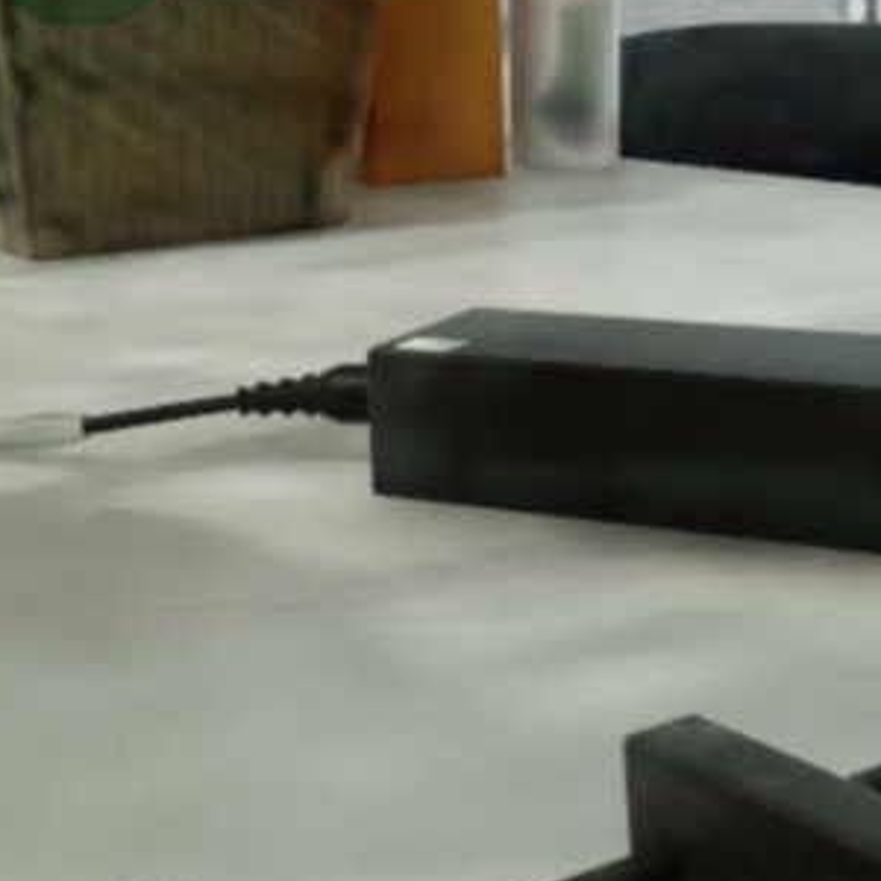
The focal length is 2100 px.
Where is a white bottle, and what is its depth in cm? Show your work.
Location: (568, 92)
Endpoints: (508, 41), (618, 41)
Span in pixels = 618 - 508 = 110 px
Actual span ~ 5.0 cm
Depth = focal length * actual span / span in pixels = 2100 * 5.0 / 110 = 95.5 cm
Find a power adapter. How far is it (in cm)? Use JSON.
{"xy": [635, 427], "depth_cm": 39.2}
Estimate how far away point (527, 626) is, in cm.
34.2
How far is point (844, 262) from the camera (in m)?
0.680
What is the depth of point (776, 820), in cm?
19.1
